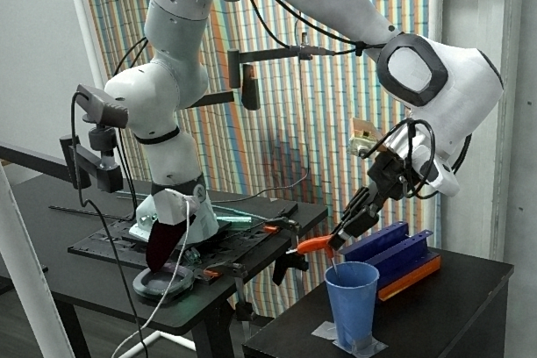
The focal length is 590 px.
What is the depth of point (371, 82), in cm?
195.0
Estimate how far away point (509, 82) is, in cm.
180.5
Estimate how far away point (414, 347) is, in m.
1.012
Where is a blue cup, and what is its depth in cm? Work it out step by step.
Pixel: (358, 324)
Endpoints: (348, 262), (365, 336)
Apparent size = √((365 - 348)² + (336 - 262)²) = 76 px
Real size ≈ 13.1 cm
Distance = focal length × real size / apparent size = 590 × 13.1 / 76 = 101.7 cm
